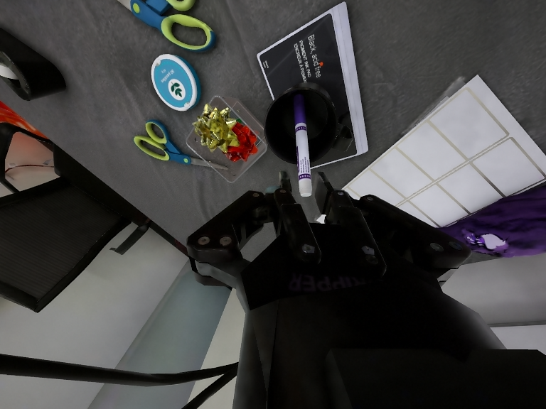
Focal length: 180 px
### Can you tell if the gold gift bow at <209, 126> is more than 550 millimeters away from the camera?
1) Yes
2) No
2

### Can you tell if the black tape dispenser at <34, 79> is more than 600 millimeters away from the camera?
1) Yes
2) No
2

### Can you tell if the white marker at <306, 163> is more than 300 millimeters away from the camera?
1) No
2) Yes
1

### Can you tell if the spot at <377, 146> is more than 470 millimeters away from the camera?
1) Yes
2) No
2

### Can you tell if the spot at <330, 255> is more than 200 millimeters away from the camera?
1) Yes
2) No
2

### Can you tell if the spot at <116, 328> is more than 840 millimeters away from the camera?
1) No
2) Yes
2

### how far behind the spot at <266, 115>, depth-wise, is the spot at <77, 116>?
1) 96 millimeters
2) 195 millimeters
2

